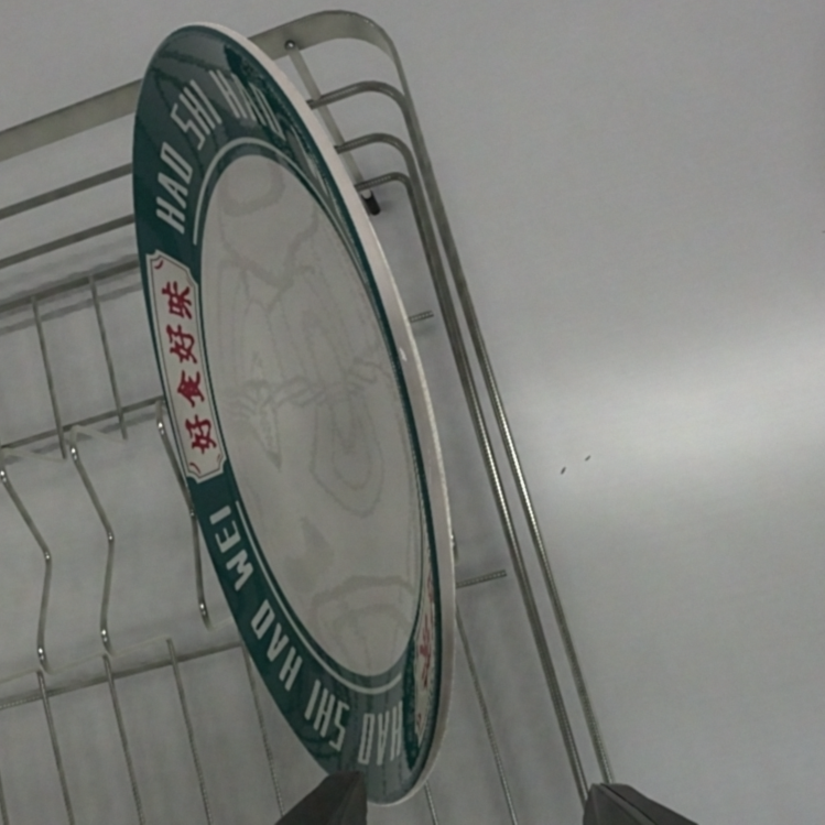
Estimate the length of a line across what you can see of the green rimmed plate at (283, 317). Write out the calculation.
True size ≈ 16.0 cm
Edges: (198, 22), (403, 801)
Apparent size = √((403 − 198)² + (801 − 22)²) = 806 px
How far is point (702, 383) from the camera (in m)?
0.316
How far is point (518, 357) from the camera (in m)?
0.329
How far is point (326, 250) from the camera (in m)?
0.151
